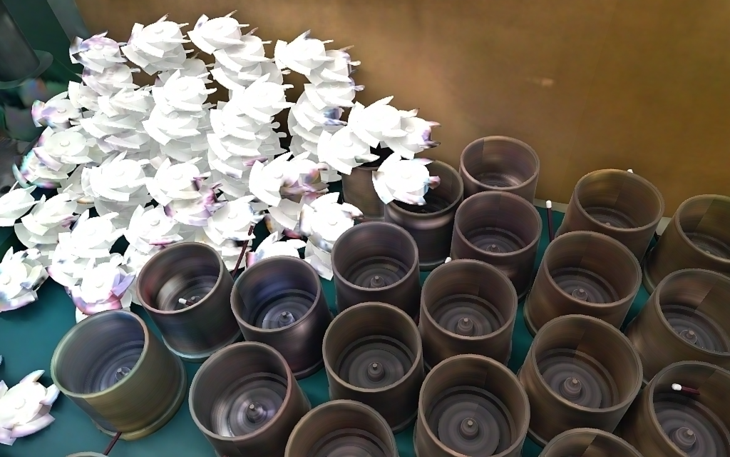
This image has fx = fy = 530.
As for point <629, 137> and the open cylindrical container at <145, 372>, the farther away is point <629, 137>.
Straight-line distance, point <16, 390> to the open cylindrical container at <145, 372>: 12 cm.
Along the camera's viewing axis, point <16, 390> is 36 cm out.
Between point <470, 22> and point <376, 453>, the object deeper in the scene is point <470, 22>.
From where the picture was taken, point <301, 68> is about 41 cm away.
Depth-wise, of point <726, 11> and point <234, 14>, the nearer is point <726, 11>.
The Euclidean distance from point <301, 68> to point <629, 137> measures 25 cm.
